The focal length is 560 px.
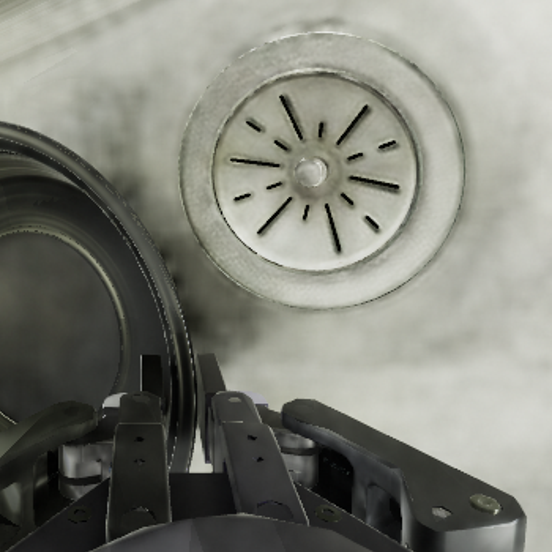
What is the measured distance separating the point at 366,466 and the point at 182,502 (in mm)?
47

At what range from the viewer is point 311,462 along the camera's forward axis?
16.5 centimetres

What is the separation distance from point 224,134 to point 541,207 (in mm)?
122

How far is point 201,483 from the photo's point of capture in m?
0.130

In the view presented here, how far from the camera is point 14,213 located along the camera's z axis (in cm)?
23.1

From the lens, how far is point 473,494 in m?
0.137

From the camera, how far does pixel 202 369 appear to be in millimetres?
192

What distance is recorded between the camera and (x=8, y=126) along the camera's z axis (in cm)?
17.9

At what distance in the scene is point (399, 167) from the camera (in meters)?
0.240

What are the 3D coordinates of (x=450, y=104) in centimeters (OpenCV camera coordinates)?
(6.3, -6.6, 22.3)

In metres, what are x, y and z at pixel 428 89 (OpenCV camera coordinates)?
(0.055, -0.073, 0.223)

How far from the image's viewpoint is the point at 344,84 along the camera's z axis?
23.4 centimetres

